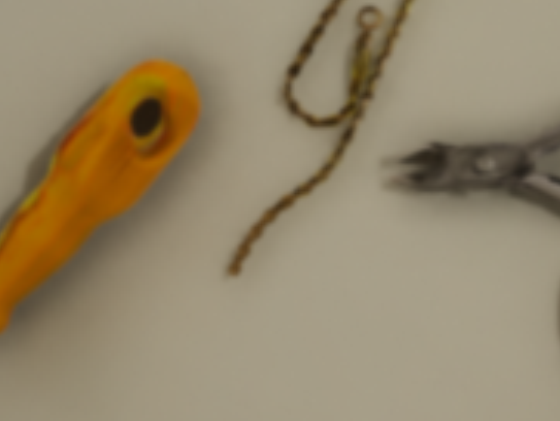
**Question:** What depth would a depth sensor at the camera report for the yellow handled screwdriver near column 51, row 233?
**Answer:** ~24.6 centimetres.

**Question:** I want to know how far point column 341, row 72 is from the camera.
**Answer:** ~24.2 centimetres.

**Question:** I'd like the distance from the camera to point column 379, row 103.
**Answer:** ~23.8 centimetres.

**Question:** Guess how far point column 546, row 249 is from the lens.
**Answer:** ~22.3 centimetres.

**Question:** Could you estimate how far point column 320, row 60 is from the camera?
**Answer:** ~24.4 centimetres.

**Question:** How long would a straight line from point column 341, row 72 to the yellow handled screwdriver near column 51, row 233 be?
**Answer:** ~8.1 centimetres.

